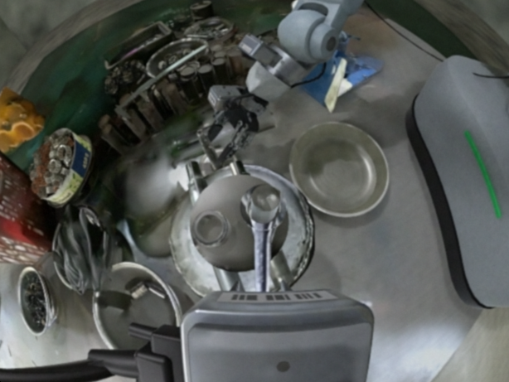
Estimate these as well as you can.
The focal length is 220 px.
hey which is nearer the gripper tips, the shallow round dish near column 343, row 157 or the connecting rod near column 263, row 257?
connecting rod
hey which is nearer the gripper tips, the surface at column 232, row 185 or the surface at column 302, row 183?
surface at column 232, row 185
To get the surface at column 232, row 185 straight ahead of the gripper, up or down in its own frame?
up
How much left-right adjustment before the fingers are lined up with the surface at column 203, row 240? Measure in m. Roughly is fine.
0.05 to the left
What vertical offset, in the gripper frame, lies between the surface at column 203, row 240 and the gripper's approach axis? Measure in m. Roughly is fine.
0.03 up
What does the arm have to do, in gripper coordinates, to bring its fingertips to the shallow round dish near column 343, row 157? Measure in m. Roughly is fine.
0.20 to the right, 0.10 up, 0.33 forward
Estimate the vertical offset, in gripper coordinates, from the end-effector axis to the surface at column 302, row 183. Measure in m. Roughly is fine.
0.05 up
